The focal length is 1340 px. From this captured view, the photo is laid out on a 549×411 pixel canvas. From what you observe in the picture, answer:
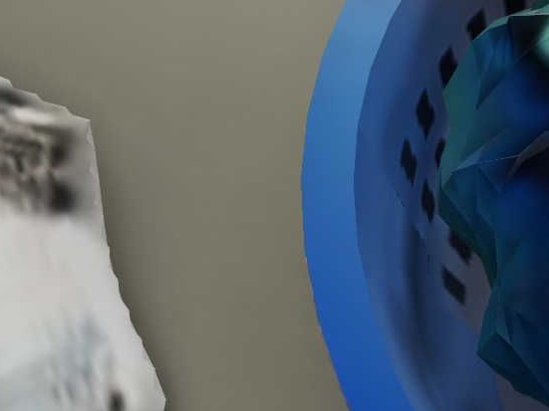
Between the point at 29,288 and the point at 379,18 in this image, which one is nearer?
the point at 379,18

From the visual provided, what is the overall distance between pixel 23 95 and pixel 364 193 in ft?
0.345

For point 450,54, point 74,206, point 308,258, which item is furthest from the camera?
point 74,206

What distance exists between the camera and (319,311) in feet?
0.722

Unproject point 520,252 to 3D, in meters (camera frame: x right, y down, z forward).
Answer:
(0.042, 0.008, 0.229)

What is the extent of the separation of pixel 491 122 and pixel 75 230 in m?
0.100

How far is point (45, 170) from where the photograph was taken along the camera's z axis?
0.298m

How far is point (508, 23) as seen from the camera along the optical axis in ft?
0.804

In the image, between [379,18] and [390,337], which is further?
[379,18]

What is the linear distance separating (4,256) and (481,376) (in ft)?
0.344

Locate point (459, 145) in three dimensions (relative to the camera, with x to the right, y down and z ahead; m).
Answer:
(0.034, -0.011, 0.244)

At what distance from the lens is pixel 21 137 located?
0.985 ft

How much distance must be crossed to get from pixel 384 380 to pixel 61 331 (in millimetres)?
95

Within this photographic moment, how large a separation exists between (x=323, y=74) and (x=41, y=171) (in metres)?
0.082

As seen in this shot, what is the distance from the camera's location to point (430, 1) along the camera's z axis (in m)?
0.263

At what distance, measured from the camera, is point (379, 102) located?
0.250m

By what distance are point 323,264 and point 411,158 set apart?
2.00 inches

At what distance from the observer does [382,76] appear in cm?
25.1

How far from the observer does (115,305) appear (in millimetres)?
293

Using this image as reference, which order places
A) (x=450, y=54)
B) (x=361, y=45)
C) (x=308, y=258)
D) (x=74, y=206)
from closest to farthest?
(x=308, y=258), (x=361, y=45), (x=450, y=54), (x=74, y=206)

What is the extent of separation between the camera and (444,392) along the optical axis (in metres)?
0.263

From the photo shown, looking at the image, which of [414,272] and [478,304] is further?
[478,304]

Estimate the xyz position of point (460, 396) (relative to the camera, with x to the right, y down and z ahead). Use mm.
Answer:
(38, 39, 270)
